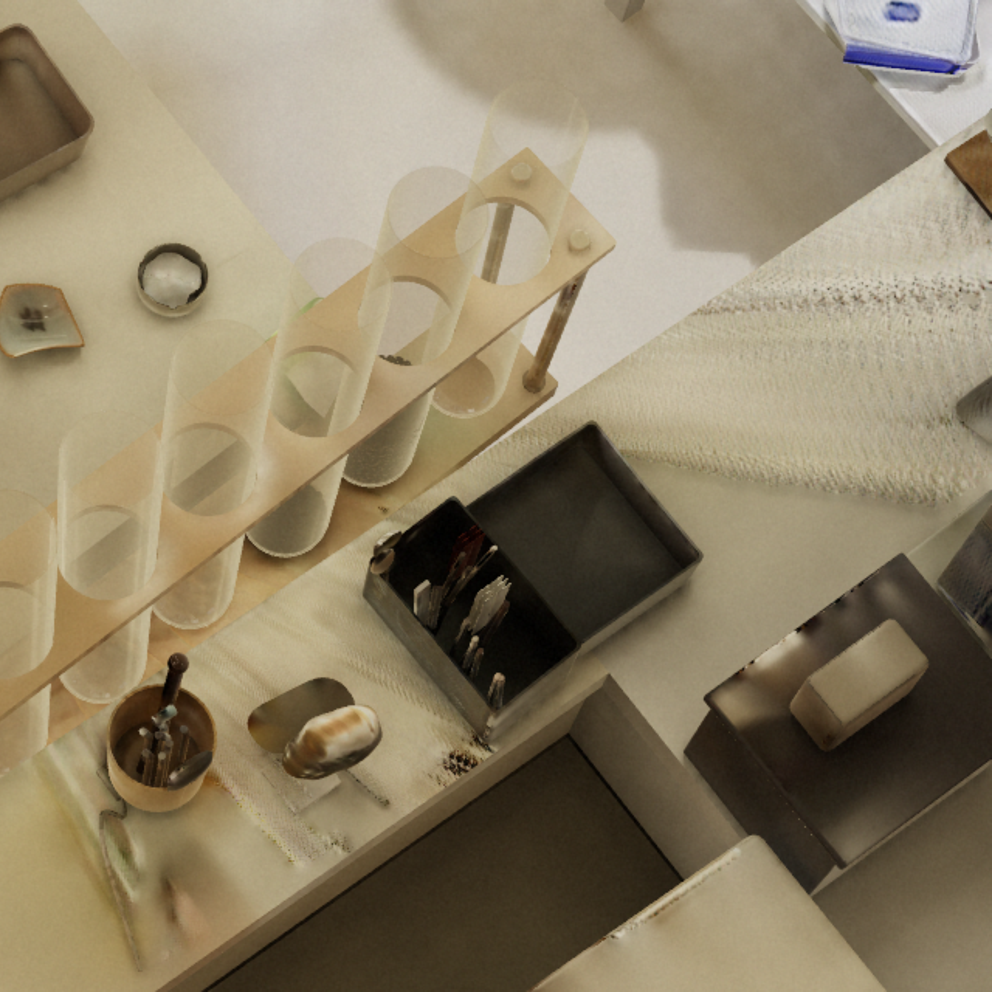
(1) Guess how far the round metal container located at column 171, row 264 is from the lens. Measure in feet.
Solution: The camera is 13.3ft from the round metal container located at column 171, row 264.
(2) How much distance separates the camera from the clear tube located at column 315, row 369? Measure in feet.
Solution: Estimated at 11.2ft.
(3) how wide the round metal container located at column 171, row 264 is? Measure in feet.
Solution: 0.3ft or so.
